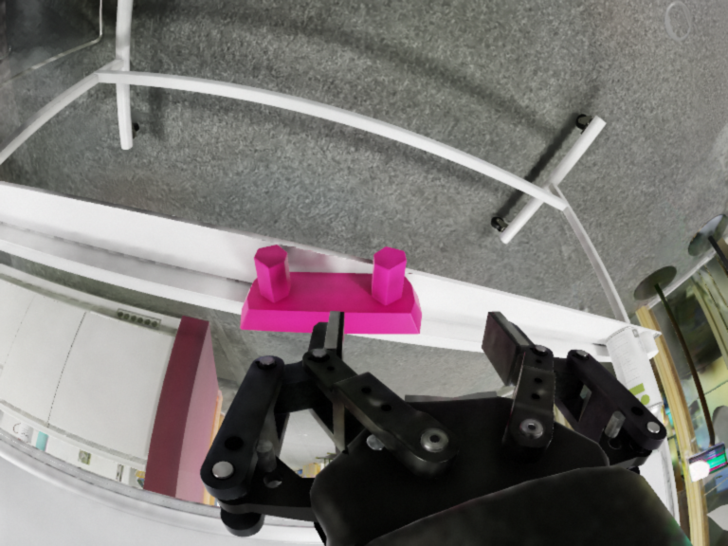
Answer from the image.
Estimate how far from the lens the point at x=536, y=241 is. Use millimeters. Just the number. 1197
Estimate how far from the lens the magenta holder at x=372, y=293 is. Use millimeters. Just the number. 264
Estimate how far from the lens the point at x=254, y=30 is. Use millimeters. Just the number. 607
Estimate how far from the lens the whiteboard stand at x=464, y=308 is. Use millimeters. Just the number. 340
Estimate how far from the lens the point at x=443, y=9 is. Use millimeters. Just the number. 574
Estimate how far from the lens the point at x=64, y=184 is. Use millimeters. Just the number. 889
